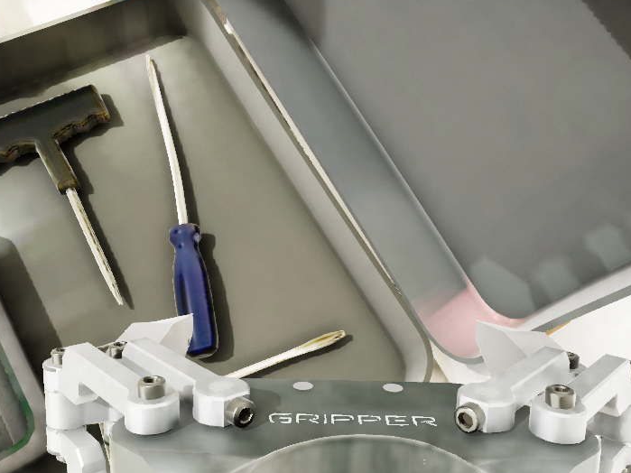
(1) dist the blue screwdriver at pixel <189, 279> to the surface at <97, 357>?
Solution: Around 8.9 inches.
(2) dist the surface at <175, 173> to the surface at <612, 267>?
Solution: Around 9.9 inches.
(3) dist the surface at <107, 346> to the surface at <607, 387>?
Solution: Around 11.0 inches.
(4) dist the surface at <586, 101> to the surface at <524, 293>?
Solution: Around 4.3 inches.
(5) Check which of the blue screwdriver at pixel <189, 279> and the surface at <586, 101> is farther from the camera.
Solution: The blue screwdriver at pixel <189, 279>.
